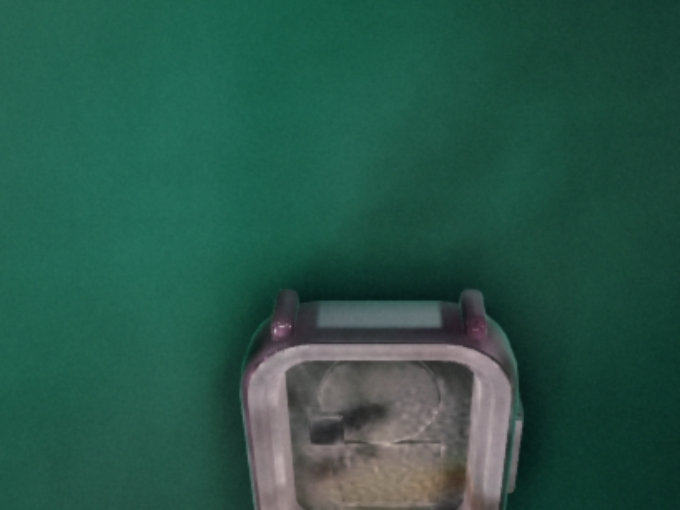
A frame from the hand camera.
Quick one: depth of the watch case at (336, 394) (millimetres)? Number only. -> 119
What distance separates pixel (418, 406) from the camera (millimetres)? Number only. -> 119
How much distance separates the camera from pixel (537, 372) (millimetres)? Number only. -> 124
Would you say pixel (198, 115) lies more than 300 mm from where the camera is? Reply YES or NO. -> NO
is the camera less than 70 mm away from pixel (667, 482)
Reply YES or NO. -> NO
Work out how far the watch case at (336, 394) is from pixel (198, 115). (in millimetres) Number only. -> 41
